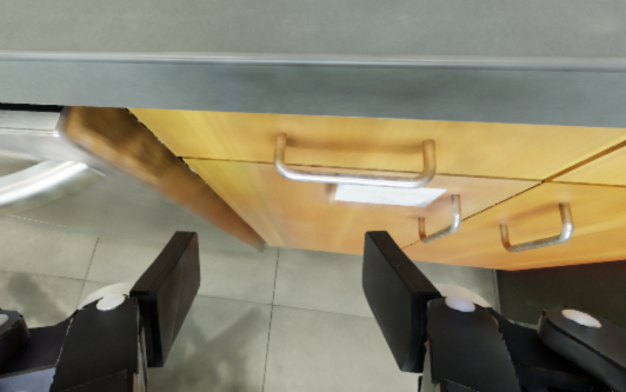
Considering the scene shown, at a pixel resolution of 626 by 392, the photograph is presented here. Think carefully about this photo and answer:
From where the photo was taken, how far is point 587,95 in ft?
0.376

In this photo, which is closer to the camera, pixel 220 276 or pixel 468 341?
pixel 468 341

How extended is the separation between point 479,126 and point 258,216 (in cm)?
34.8

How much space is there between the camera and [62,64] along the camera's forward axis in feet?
0.351

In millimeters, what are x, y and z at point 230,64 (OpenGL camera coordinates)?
(-31, 48, -104)

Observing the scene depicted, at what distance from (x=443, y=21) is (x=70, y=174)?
22.2 centimetres

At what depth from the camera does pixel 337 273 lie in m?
0.915

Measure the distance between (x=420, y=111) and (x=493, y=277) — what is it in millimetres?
941

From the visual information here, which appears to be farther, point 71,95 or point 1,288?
point 1,288

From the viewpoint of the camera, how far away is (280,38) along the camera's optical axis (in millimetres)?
104

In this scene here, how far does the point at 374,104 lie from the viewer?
4.91 inches

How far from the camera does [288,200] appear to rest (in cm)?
37.0

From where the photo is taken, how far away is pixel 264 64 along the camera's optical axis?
104 millimetres

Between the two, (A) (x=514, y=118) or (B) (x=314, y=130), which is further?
(B) (x=314, y=130)

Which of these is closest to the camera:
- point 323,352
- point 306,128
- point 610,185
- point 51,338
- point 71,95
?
point 51,338

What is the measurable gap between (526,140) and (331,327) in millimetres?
788

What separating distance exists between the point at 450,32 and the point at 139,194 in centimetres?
25.8

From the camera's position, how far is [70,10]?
0.110m

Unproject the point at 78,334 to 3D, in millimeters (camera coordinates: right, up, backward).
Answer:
(-43, -25, -51)

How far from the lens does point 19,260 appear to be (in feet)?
2.984

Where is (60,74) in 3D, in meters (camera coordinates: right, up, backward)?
(-0.108, 0.052, -0.114)

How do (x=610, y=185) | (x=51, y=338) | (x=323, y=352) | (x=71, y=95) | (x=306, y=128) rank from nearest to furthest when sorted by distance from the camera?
(x=51, y=338) → (x=71, y=95) → (x=306, y=128) → (x=610, y=185) → (x=323, y=352)

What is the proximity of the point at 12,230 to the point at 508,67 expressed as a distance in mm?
1394
